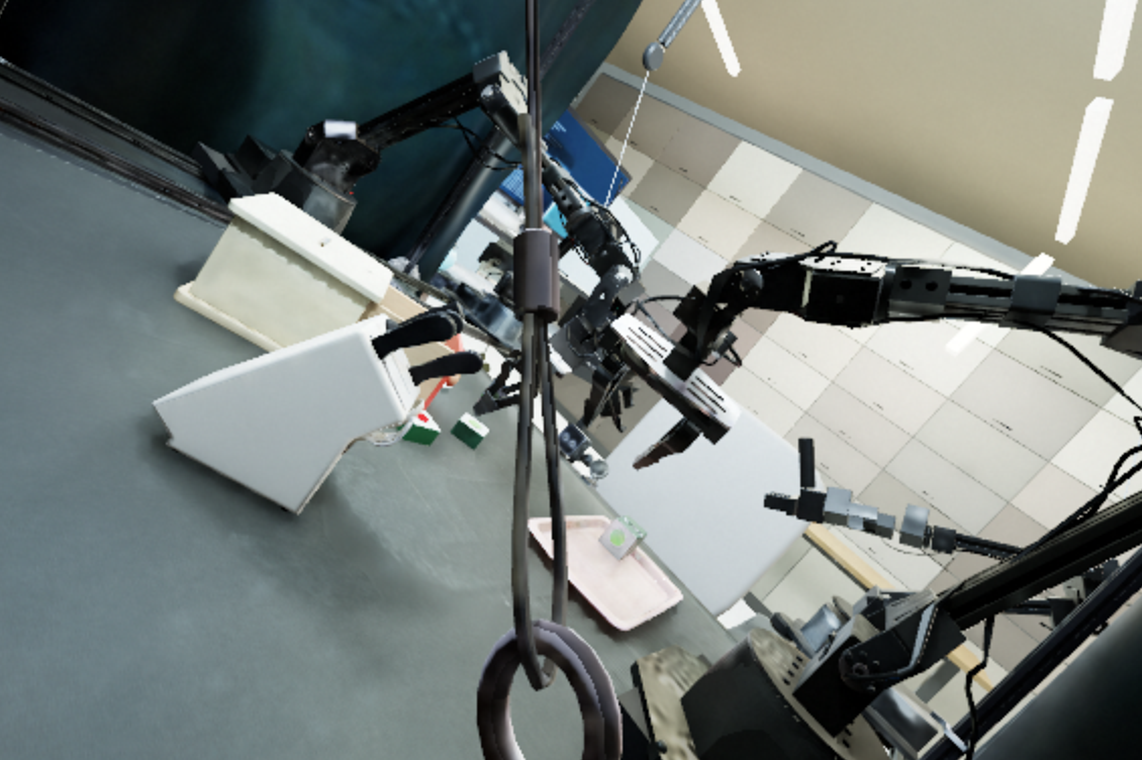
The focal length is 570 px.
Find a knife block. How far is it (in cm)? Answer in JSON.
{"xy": [302, 397], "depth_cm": 35.6}
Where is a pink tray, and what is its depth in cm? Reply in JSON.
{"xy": [639, 581], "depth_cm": 68.5}
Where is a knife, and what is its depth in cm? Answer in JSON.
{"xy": [437, 330], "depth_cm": 35.3}
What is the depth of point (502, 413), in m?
0.90
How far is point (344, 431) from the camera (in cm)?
36.6
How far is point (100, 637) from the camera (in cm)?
24.2
